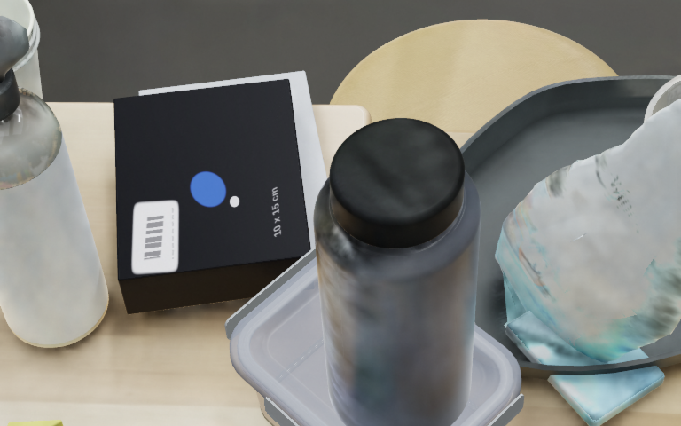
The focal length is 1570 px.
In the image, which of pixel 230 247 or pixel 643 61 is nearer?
pixel 230 247

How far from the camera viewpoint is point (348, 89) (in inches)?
56.08

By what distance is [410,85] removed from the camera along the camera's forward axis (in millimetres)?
1423

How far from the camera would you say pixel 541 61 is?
56.35 inches

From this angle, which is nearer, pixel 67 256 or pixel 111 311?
pixel 67 256

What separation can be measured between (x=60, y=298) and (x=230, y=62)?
1.549 metres

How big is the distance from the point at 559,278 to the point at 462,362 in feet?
0.393

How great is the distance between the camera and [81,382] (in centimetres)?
102.9

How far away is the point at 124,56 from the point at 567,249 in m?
1.700

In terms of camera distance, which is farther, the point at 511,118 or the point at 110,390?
the point at 511,118

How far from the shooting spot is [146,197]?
3.433ft

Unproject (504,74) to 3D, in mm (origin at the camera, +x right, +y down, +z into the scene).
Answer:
(149, -125, 1424)

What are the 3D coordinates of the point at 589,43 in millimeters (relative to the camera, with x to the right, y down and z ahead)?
(395, -268, 2502)

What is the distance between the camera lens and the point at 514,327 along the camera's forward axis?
102.3 centimetres

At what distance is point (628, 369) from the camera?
39.38 inches

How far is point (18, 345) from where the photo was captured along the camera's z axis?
1049 millimetres

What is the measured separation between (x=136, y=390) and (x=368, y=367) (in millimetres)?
231
